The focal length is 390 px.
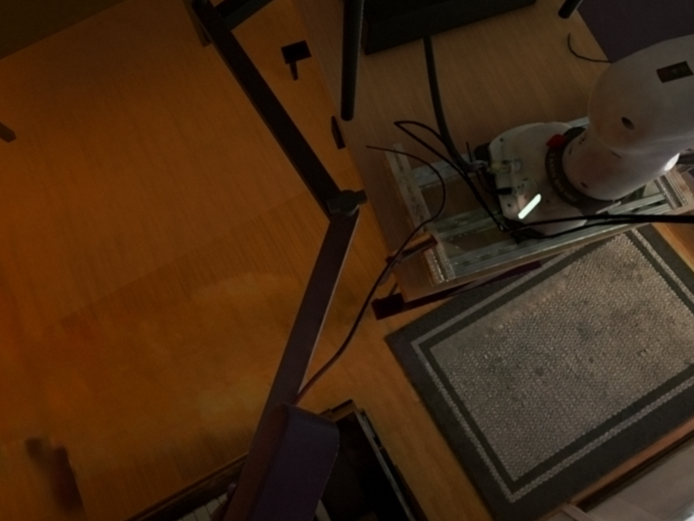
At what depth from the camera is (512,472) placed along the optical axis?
1.414m

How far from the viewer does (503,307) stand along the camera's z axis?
1541 mm

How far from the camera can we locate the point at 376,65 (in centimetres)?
90.4

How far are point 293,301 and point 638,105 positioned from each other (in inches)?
49.52

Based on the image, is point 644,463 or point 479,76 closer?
point 479,76

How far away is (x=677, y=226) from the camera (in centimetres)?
164.2

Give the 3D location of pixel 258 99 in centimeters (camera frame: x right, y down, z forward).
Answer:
(-8.9, -15.9, 37.6)

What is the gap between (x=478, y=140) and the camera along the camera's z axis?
866mm

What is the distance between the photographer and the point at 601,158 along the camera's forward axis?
557mm

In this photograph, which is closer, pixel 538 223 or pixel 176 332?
pixel 538 223

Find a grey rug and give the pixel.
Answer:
[525,419]

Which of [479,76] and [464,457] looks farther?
[464,457]

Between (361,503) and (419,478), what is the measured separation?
0.797m

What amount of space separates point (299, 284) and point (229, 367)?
411 mm

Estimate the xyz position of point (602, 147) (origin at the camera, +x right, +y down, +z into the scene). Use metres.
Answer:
(0.327, -0.147, 0.540)

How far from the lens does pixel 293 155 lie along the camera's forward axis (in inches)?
14.32

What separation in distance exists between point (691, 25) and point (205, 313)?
1893 mm

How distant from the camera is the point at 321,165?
36.2cm
